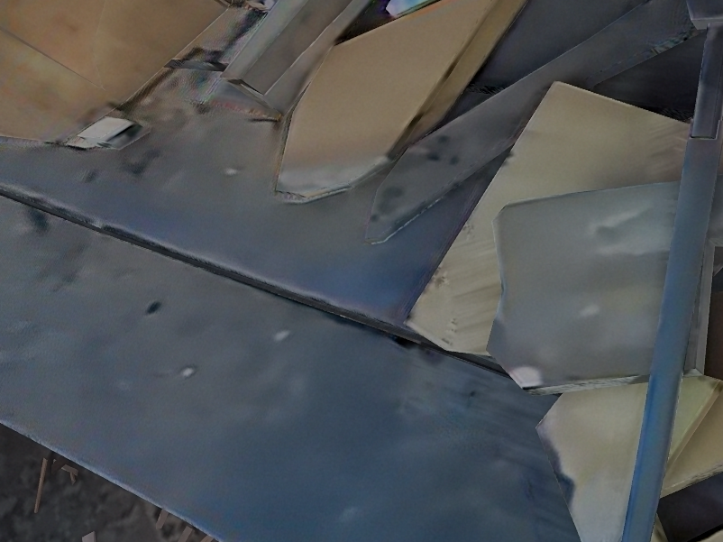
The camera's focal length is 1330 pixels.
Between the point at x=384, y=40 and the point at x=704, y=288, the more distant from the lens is the point at x=384, y=40.
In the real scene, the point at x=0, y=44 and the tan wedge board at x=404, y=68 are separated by 45.5 centimetres, point to point.
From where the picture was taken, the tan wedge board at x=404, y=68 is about 112.2 centimetres away.
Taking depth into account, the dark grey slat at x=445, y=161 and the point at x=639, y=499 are 36.2 centimetres apart.
